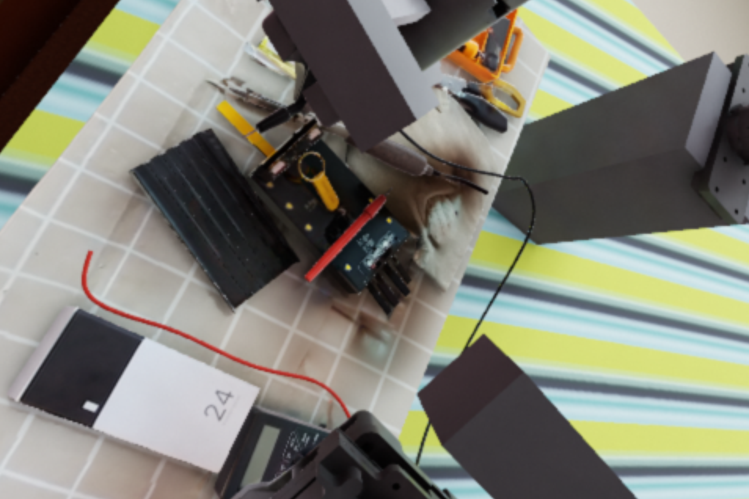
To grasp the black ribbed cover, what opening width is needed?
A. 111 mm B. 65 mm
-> B
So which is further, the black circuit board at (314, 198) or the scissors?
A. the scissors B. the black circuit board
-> A
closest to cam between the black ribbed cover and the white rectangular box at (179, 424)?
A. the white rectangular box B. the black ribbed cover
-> A
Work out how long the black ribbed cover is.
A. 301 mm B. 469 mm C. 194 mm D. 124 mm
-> D
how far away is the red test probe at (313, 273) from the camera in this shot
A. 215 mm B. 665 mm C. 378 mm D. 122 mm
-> C
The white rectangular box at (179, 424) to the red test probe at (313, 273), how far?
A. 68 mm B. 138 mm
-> B
